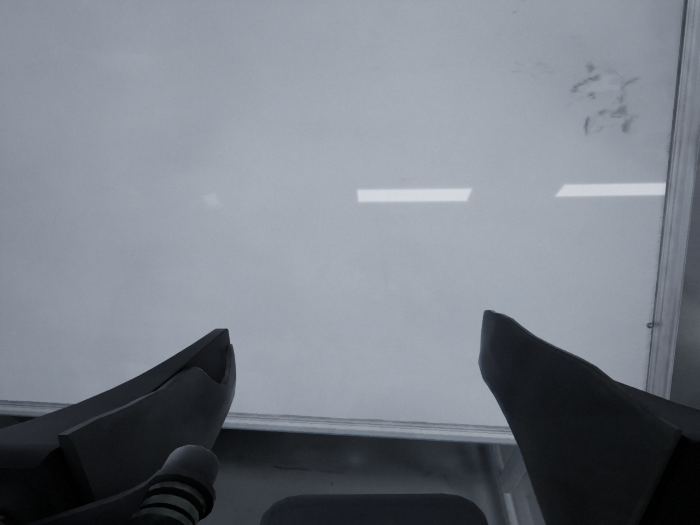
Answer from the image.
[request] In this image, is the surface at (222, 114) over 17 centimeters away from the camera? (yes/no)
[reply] yes
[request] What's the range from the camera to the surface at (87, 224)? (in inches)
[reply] Approximately 13.4 inches.
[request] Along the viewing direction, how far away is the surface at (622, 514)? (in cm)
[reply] About 6.1 centimeters.
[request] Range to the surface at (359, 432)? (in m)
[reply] About 0.332 meters.
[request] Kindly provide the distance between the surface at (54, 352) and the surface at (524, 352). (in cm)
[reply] About 48.0 centimeters apart.
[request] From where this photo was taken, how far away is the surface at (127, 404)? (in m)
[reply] 0.068 meters or so.
